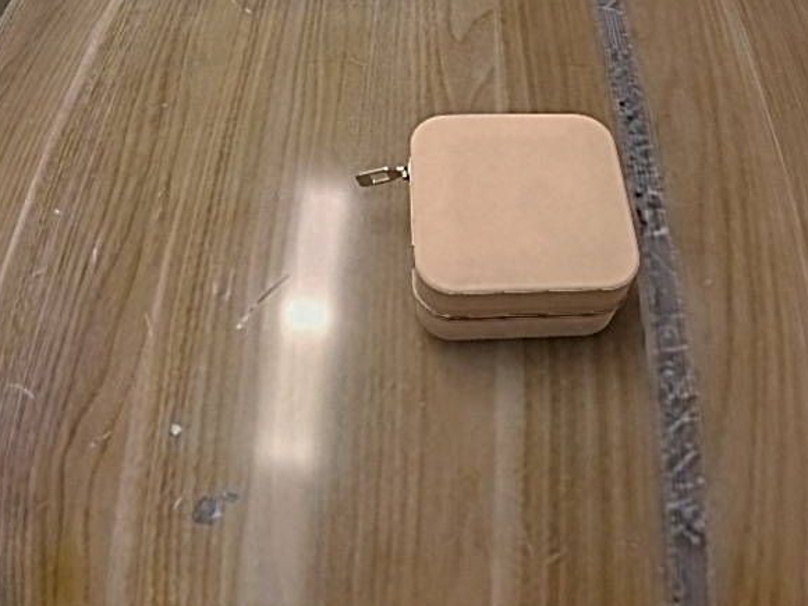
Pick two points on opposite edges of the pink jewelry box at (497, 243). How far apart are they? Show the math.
Actual size ≈ 10.7 cm
Edge pixels: (493, 114), (501, 338)
Size in the image = √((501 − 493)² + (338 − 114)²) = 224 px
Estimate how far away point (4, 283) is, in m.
0.34
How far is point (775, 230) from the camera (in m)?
0.35
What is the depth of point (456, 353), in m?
0.32
